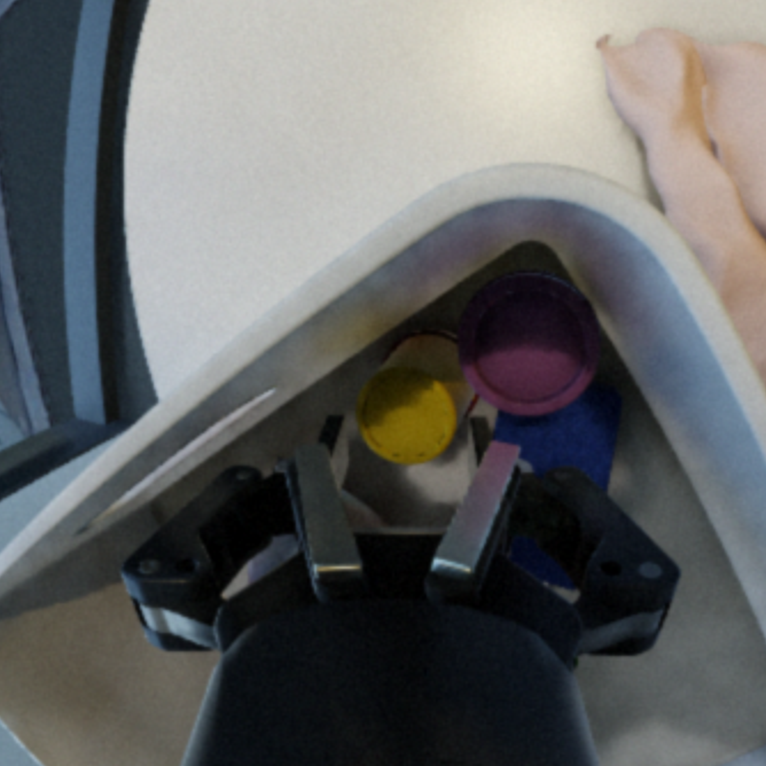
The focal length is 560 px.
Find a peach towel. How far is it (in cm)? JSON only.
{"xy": [728, 141], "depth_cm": 18.8}
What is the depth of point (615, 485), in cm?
24.1
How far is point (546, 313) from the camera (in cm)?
17.8
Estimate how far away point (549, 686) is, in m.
0.076
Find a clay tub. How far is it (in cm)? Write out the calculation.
Pixel: (395, 409)
Opposite edges: (378, 370), (460, 423)
Span in the image = sqrt((460 - 378)^2 + (423 - 370)^2) = 98 px
Physical span: about 3.4 cm
Distance from the camera = focal length * physical span / span in the image = 560 * 3.4 / 98 = 19.4 cm
